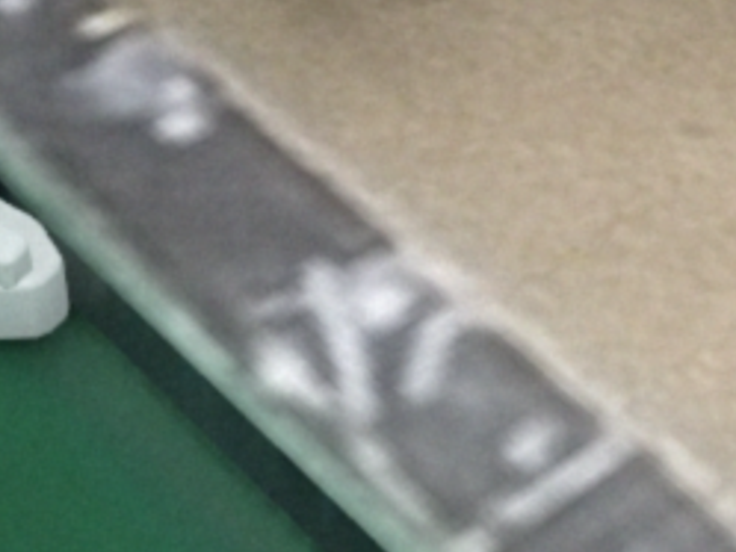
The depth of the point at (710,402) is 24 centimeters.
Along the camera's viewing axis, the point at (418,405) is 24 centimeters out.
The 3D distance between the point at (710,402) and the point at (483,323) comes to 3 centimeters.
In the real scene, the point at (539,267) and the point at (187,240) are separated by 4 centimeters, point to point.
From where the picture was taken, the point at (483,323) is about 25 centimeters away.
